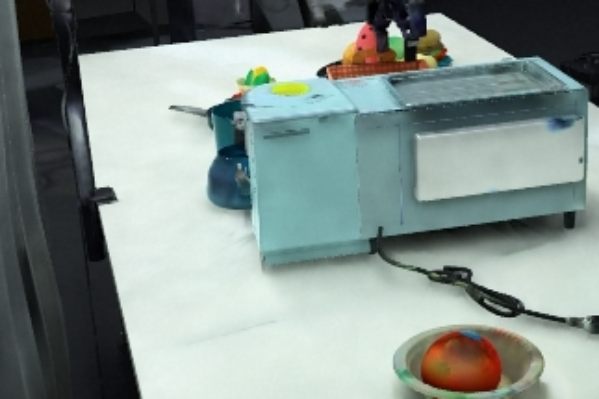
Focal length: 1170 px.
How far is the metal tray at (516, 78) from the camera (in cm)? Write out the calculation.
Physical size ≈ 22.8 cm
Edges: (389, 92), (552, 76)
Size in the image = √((552 - 389)² + (92 - 76)²) = 164 px
Depth = focal length · physical size / size in the image = 1170 · 22.8 / 164 = 162.7 cm
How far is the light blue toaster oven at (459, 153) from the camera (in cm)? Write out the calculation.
Physical size ≈ 45.3 cm
Edges: (250, 175), (587, 141)
Size in the image = √((587 - 250)² + (175 - 141)²) = 339 px
Depth = focal length · physical size / size in the image = 1170 · 45.3 / 339 = 156.3 cm
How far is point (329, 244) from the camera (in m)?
1.574
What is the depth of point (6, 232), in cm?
169.1
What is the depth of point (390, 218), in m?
1.566
